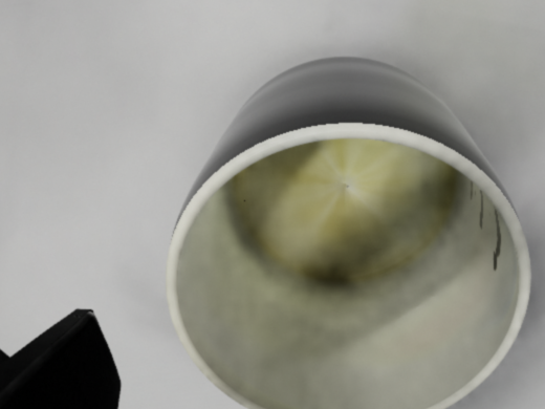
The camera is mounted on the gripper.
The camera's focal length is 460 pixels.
Of the two, the spot at pixel column 201, row 321 and the mug located at column 293, row 239, which one is farther back?

the mug located at column 293, row 239

Of the spot at pixel column 501, row 30 and the spot at pixel column 68, row 44, which one is farther from the camera?

the spot at pixel column 68, row 44

Between the mug located at column 293, row 239 and the spot at pixel column 540, row 174, how far is it?

106 millimetres

Tell me how far into the scene the spot at pixel column 63, row 365 sits, measured from the camera.

71 millimetres

